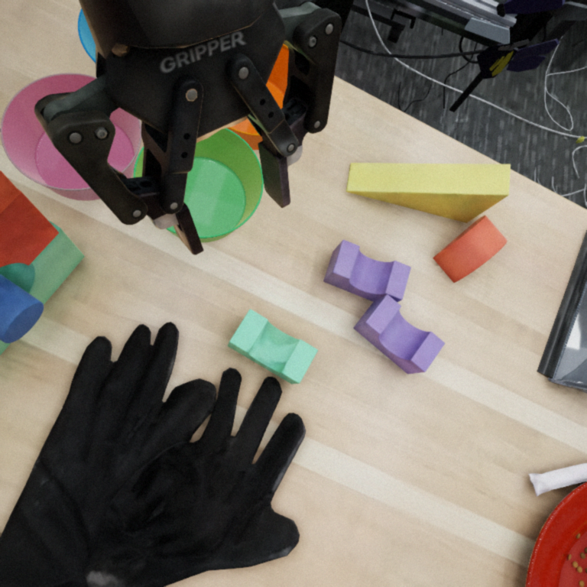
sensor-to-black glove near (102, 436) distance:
38.6 cm
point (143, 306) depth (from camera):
43.1 cm
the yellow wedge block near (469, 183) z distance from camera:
46.3 cm
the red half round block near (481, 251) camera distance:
47.2 cm
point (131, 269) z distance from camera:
43.7 cm
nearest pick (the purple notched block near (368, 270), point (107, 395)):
point (107, 395)
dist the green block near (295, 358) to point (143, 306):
15.5 cm
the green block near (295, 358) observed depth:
41.0 cm
